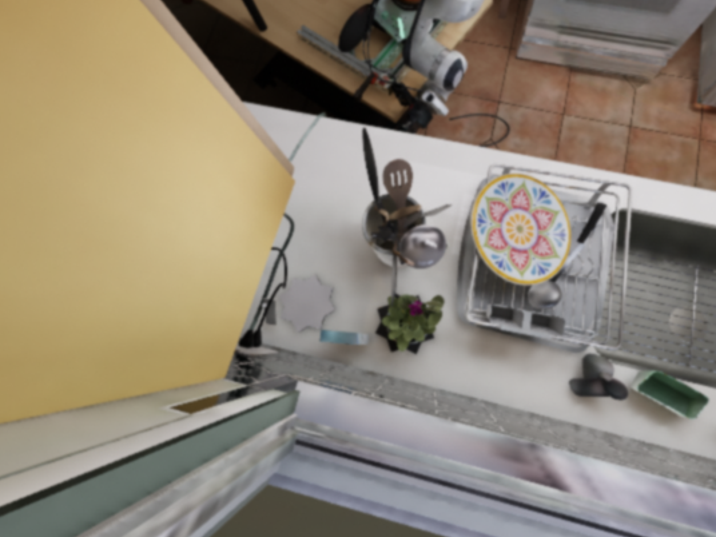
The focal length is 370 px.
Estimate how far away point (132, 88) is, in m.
0.266
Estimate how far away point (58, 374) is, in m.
0.257
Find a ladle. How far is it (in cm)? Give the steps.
Location: (418, 242)
Edges: (400, 254), (445, 238)
Apparent span = √((445 - 400)² + (254 - 238)²) = 48 px
Physical span ≈ 8.7 cm
Distance = focal length · physical span / apparent span = 370 · 8.7 / 48 = 67.1 cm
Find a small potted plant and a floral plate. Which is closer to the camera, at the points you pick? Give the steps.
Small potted plant: at (416, 322), depth ≈ 78.5 cm
Floral plate: at (528, 229), depth ≈ 87.6 cm
Depths: 78.5 < 87.6
Closer to the camera: small potted plant
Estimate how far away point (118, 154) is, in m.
0.266
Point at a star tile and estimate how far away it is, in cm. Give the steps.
Location: (313, 307)
Edges: (292, 322), (321, 284)
Apparent span = √((321 - 292)² + (322 - 284)²) = 48 px
Physical span ≈ 11.8 cm
Distance = focal length · physical span / apparent span = 370 · 11.8 / 48 = 91.0 cm
